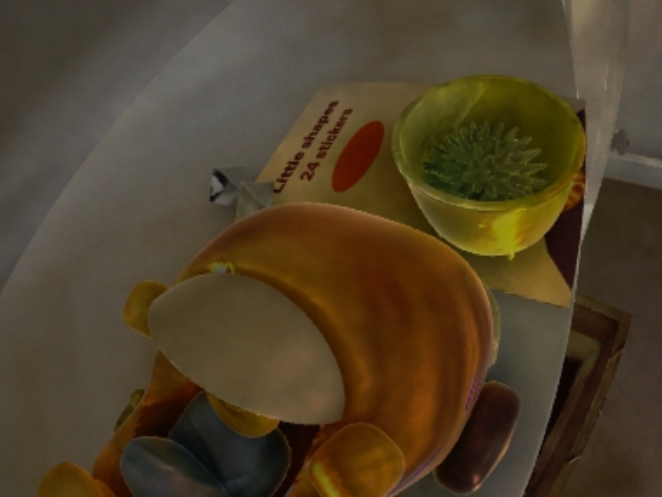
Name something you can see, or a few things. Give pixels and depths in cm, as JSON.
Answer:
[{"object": "spiky ball", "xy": [457, 174], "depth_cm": 11.1}, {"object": "orange toy", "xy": [270, 355], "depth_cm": 5.6}]

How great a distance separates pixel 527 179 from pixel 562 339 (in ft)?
0.16

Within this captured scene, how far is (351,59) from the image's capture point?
0.22 meters

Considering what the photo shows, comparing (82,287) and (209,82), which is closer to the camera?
(82,287)

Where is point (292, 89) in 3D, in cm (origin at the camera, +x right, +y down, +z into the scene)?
(-2.3, -10.1, 22.5)

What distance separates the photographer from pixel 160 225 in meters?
0.20

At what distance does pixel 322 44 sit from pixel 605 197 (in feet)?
3.00

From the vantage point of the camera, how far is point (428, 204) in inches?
4.03

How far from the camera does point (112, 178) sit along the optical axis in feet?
0.86

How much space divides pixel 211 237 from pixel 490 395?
143 mm

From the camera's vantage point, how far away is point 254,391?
2.00 inches

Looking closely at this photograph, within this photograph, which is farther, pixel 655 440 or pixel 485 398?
pixel 655 440

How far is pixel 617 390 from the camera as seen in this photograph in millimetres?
583

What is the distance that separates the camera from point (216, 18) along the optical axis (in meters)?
0.41

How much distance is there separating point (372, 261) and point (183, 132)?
229 mm

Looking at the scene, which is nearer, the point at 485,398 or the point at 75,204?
the point at 485,398

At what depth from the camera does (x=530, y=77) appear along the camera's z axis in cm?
15.9

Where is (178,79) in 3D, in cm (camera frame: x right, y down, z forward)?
(-14.7, -16.8, 32.4)
